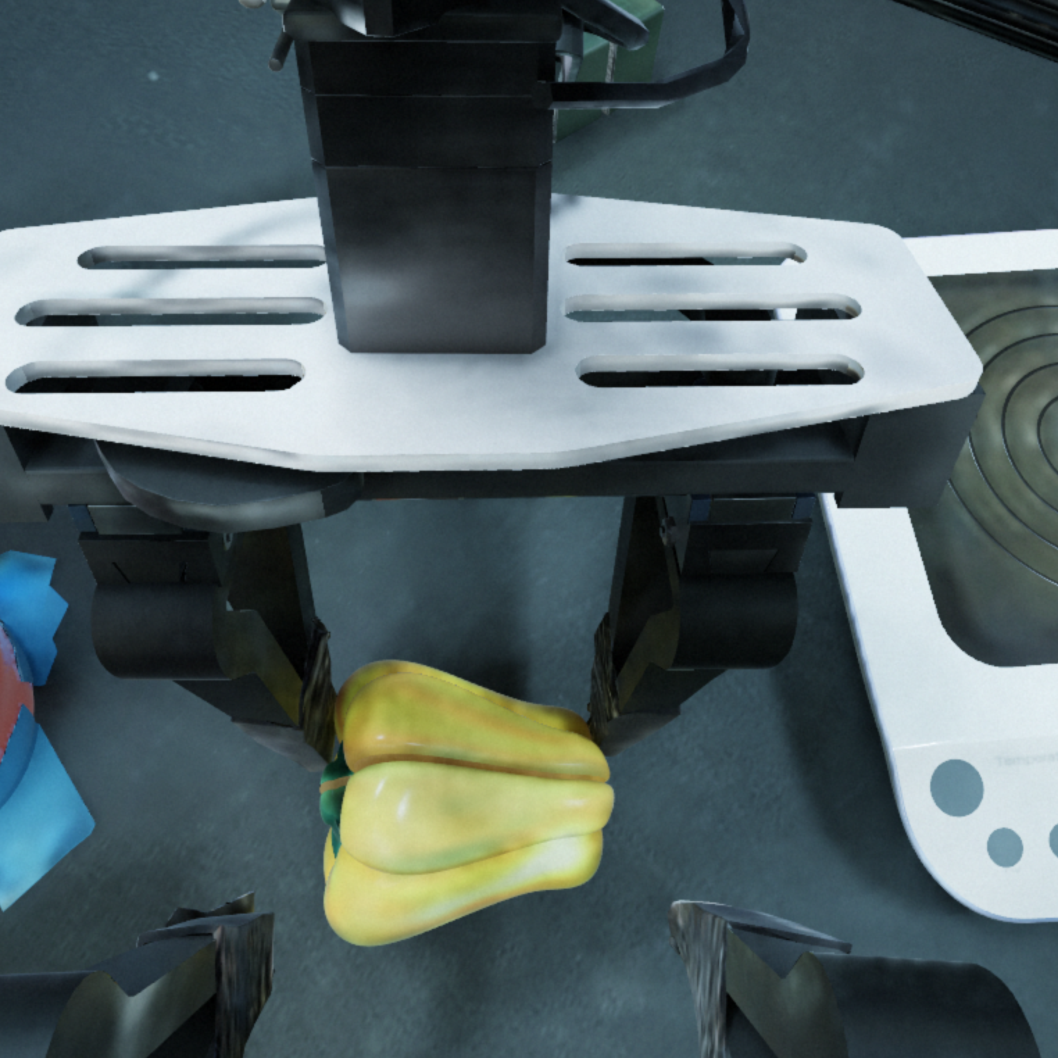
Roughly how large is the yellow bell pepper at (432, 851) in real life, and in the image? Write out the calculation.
Real span ~ 5.8 cm
Edges: (323, 856), (602, 844)
Span in pixels = sqrt((602 - 323)**2 + (856 - 844)**2) = 279 px
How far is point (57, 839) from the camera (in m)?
0.236
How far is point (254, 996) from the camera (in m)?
0.155
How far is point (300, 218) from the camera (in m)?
0.158
